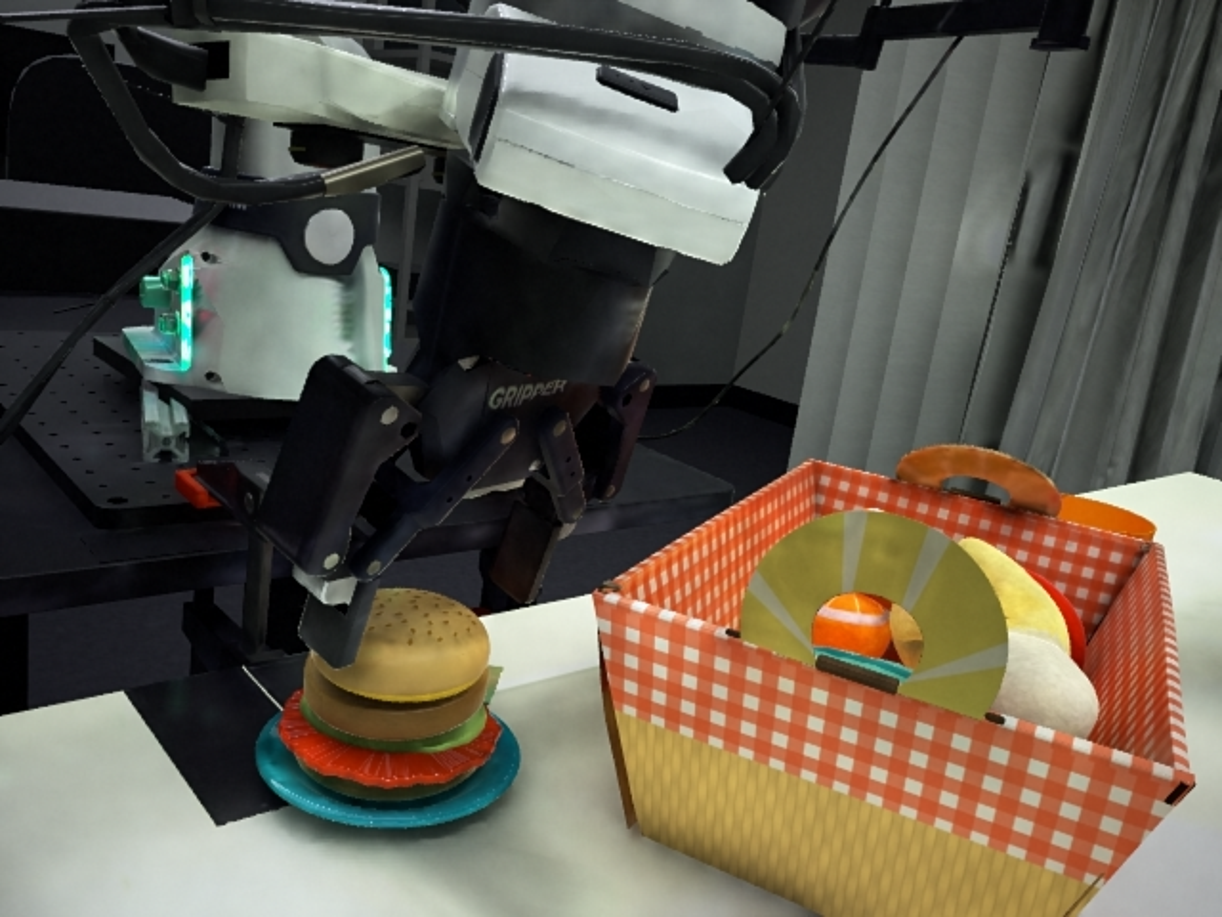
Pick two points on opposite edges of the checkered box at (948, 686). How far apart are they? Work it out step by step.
Real size: about 20.1 cm
Edge pixels: (607, 726), (1177, 660)
Size in pixels = sqrt((1177 - 607)^2 + (726 - 660)^2) = 574 px
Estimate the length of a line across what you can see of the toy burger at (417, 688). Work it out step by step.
Real size: about 7.9 cm
Edge pixels: (317, 781), (484, 627)
Size in pixels = sqrt((484 - 317)^2 + (781 - 627)^2) = 227 px
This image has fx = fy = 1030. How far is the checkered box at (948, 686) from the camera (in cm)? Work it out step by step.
Distance from the camera = focal length * real size / size in pixels = 1030 * 20.1 / 574 = 36.1 cm
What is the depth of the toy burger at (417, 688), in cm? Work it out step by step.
Distance from the camera = focal length * real size / size in pixels = 1030 * 7.9 / 227 = 35.8 cm
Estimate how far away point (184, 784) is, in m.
0.372
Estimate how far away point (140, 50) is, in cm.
27.4
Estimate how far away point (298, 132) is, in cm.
32.0
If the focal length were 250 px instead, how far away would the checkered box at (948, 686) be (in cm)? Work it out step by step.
Distance from the camera = focal length * real size / size in pixels = 250 * 20.1 / 574 = 8.8 cm
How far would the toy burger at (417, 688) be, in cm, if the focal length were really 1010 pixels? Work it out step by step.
Distance from the camera = focal length * real size / size in pixels = 1010 * 7.9 / 227 = 35.1 cm
